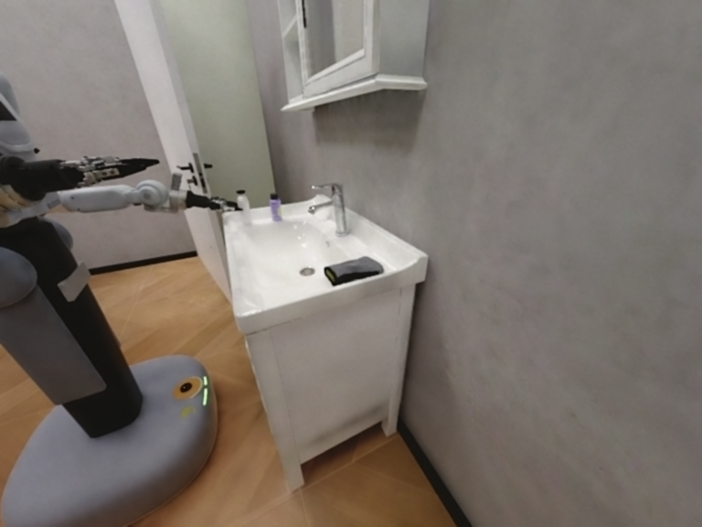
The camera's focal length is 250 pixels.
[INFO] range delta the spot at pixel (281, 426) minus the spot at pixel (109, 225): -147.1 cm
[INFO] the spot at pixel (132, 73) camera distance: 186.5 cm
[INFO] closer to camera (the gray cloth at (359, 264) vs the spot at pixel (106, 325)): the gray cloth at (359, 264)
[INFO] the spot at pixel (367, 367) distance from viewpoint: 76.6 cm
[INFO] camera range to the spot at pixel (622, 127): 30.0 cm
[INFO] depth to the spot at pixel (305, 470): 93.2 cm
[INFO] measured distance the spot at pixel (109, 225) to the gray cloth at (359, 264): 260.9 cm
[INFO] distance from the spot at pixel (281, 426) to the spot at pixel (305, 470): 38.9 cm
